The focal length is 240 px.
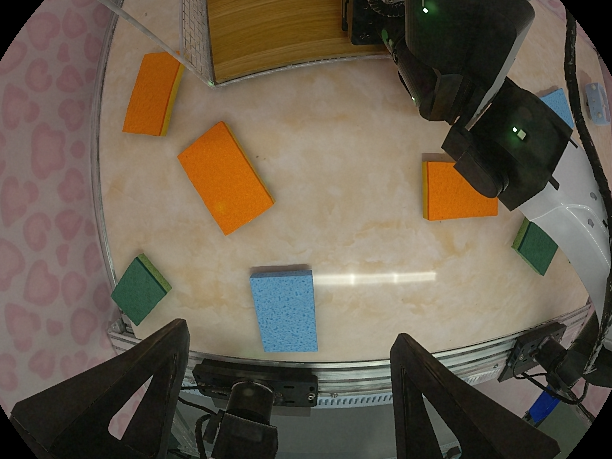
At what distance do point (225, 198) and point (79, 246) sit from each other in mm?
322

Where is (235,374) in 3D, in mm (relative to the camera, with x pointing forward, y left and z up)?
(303, 105, -218)

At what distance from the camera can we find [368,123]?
0.245 m

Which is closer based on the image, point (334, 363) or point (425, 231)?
point (425, 231)

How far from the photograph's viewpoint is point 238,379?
0.300 m

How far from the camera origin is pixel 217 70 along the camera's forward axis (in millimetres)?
218

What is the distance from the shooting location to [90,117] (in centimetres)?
27.9

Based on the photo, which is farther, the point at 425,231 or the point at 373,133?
the point at 425,231

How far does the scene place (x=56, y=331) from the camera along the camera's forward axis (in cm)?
21.0

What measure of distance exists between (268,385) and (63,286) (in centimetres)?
38.0

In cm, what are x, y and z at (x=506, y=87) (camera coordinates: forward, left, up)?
(11.7, -15.7, 11.1)

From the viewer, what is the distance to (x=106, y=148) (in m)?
0.252

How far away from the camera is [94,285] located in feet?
1.048

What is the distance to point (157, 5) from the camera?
0.197m

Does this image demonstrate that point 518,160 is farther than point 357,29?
No

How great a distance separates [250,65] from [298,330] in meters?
0.324

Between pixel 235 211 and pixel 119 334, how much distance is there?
36.8 centimetres
